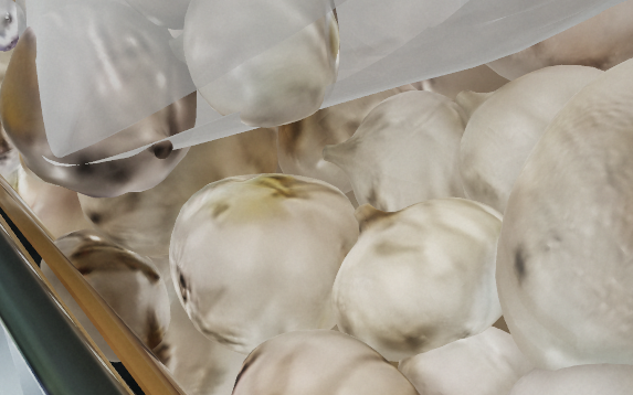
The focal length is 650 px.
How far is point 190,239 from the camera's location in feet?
0.635

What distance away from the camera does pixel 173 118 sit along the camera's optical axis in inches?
7.86

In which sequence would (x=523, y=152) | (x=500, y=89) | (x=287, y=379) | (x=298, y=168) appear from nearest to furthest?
(x=287, y=379) → (x=523, y=152) → (x=500, y=89) → (x=298, y=168)

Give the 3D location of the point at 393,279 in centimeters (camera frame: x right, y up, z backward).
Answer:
(1.9, -2.0, -16.1)

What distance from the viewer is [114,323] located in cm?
16.5

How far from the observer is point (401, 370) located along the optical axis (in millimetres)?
165

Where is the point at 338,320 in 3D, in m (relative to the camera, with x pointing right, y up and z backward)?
(0.006, -0.033, -0.172)

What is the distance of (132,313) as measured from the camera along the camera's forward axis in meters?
0.228

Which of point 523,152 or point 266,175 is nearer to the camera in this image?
point 523,152

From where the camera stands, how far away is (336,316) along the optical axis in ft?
0.567

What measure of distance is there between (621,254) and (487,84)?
13.8cm

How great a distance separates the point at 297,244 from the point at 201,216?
3.0 cm

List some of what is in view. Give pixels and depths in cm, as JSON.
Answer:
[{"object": "garlic box", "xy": [19, 212], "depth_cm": 21.1}]

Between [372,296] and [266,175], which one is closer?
[372,296]

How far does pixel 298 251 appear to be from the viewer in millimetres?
189

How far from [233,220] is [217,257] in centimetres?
1.2

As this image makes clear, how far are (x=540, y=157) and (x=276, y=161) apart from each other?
134 mm

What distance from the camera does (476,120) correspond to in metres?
0.195
